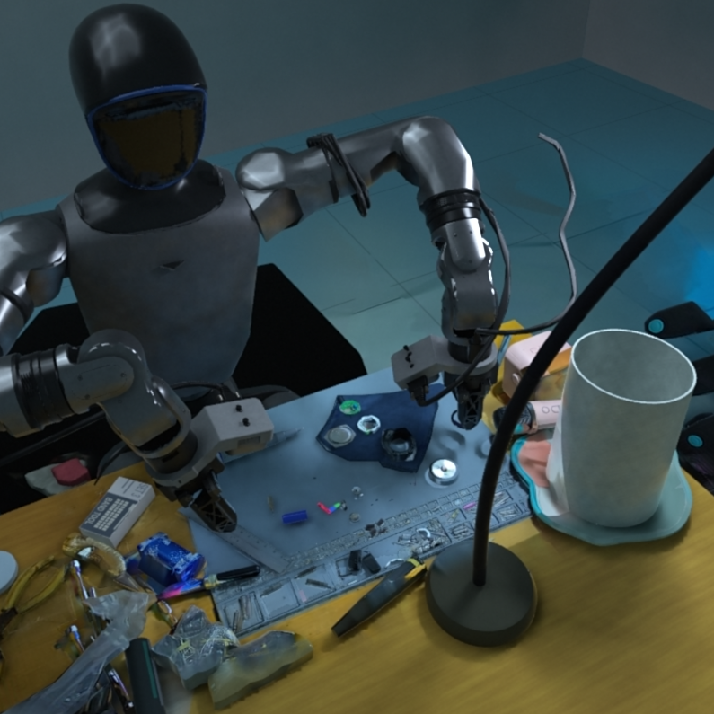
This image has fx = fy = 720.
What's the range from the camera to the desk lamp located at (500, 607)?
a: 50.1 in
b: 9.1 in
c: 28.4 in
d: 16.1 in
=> c: 28.4 in
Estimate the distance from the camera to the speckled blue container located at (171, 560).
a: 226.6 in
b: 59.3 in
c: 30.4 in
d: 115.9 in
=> c: 30.4 in
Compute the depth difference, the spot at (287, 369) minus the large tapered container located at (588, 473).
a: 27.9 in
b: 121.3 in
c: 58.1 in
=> a: 27.9 in
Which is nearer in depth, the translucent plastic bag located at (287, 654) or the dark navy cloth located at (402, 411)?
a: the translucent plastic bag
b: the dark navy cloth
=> a: the translucent plastic bag
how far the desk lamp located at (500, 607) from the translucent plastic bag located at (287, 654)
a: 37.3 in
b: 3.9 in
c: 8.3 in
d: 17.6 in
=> c: 8.3 in
